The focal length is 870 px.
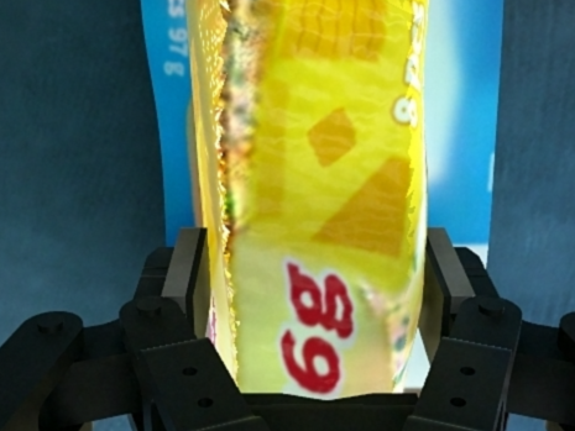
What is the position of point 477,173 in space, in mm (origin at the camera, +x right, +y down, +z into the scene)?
(54, -12, 246)

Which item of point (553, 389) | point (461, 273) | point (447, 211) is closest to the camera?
point (553, 389)

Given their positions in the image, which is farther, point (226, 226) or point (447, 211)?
point (447, 211)

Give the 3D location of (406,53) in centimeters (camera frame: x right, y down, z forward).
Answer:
(2.3, -3.1, 16.8)

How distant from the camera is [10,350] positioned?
0.16 meters

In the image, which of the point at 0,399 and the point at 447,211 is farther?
the point at 447,211

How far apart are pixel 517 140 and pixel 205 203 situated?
5.36 inches

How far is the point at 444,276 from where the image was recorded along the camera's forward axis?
18.7 cm

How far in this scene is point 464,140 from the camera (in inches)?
9.51

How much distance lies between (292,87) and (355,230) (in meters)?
0.03

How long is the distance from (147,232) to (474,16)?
140 millimetres

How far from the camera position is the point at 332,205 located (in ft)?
0.59

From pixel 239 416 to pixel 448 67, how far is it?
133 millimetres

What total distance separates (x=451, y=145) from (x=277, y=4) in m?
0.10

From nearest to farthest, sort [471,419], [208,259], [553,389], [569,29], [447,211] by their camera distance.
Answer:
1. [471,419]
2. [553,389]
3. [208,259]
4. [447,211]
5. [569,29]

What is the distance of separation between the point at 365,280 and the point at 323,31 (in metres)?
0.06

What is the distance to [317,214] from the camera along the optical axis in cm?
18.0

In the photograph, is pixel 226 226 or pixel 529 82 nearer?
pixel 226 226

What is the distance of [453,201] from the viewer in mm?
249

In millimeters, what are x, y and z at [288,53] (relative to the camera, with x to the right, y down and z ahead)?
(0, -31, 164)

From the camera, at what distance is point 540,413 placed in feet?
0.56

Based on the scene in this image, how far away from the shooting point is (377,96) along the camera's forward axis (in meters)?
0.17

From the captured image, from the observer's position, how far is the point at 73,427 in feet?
0.55
